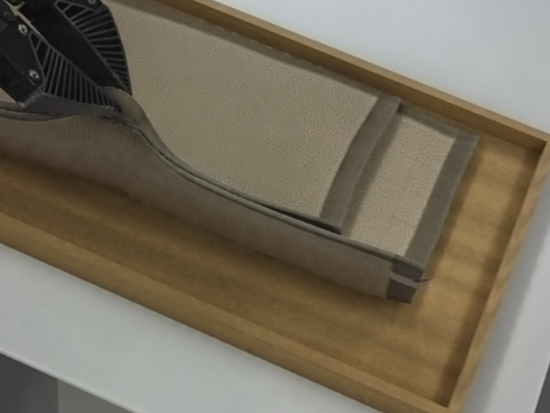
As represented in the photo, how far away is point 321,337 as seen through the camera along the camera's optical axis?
0.800 meters

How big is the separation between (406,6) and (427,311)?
0.299 metres

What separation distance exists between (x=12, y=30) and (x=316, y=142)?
1.016ft

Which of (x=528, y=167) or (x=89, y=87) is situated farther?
(x=528, y=167)

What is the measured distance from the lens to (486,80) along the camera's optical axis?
3.163ft

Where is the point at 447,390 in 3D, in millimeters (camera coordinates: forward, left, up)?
(789, -113, -121)

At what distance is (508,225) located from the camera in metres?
0.873

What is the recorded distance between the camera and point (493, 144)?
36.05 inches

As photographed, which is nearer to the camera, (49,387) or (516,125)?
(516,125)

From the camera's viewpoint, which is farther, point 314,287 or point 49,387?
point 49,387

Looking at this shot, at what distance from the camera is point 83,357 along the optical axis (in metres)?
0.778

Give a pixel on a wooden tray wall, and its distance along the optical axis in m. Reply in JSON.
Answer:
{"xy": [531, 134], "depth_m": 0.904}

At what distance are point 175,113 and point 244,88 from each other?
0.194 feet

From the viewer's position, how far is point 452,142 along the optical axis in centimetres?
90.2

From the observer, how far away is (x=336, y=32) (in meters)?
0.974

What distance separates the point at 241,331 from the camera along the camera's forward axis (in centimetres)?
77.8

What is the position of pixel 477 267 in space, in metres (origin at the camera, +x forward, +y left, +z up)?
(0.848, -0.143, -0.043)

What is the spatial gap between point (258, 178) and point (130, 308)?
133 mm
